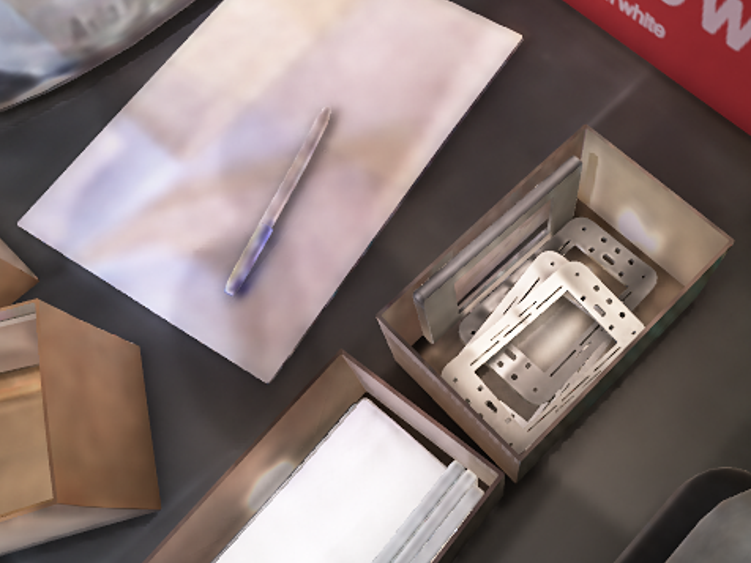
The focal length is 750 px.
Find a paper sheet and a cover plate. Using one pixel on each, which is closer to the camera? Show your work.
Paper sheet: at (122, 208), depth ≈ 49.3 cm
Cover plate: at (447, 313), depth ≈ 42.7 cm
Depths: 42.7 < 49.3
Closer to the camera: cover plate
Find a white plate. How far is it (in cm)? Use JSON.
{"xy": [418, 513], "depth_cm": 34.4}
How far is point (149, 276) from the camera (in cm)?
47.4
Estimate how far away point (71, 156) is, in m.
0.512
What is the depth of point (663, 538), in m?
0.320
